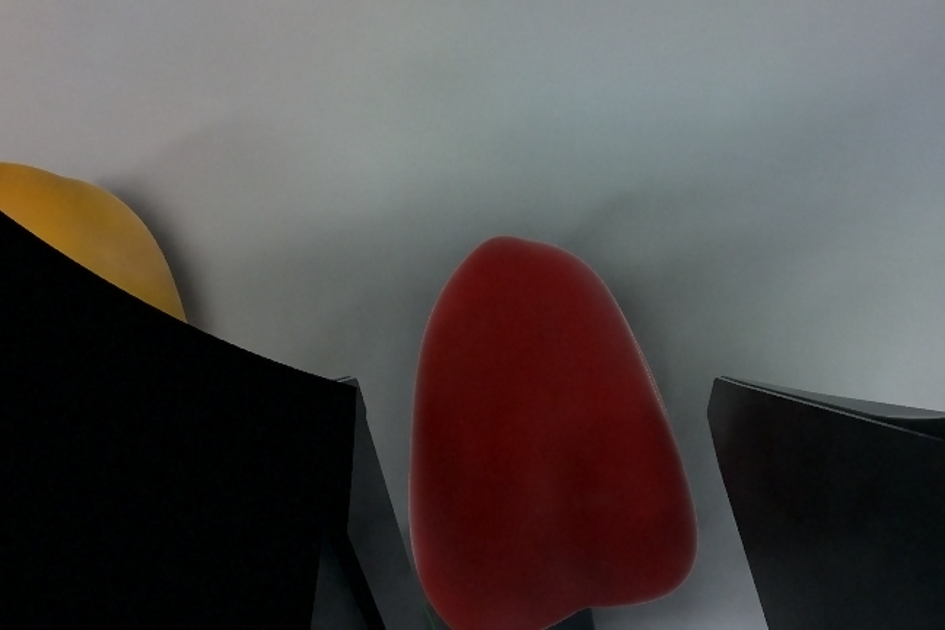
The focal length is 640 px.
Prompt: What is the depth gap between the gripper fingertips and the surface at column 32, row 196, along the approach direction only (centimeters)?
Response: 4.3 cm

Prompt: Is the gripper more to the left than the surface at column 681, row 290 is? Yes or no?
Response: yes

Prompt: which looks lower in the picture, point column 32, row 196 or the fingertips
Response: the fingertips

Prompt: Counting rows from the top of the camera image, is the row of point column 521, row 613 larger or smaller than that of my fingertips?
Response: larger

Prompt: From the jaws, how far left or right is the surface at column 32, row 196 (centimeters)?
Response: 12.2 cm left

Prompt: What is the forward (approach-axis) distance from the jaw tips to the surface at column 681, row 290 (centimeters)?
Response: 3.8 cm

